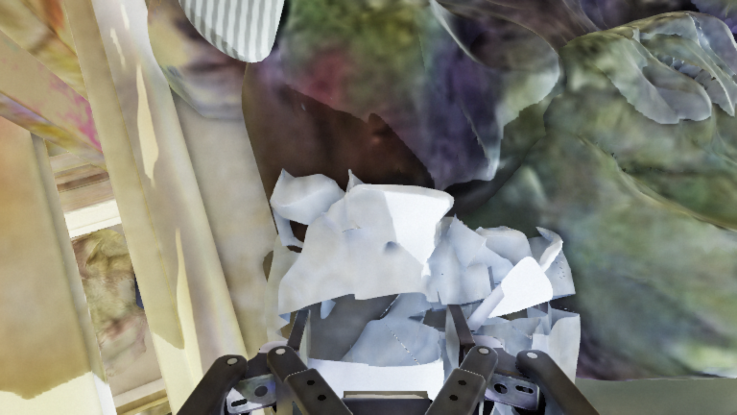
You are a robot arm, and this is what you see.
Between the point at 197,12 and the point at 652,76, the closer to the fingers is the point at 197,12.
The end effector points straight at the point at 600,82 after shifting 137 mm to the right and 133 mm up.
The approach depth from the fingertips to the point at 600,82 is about 49 mm.
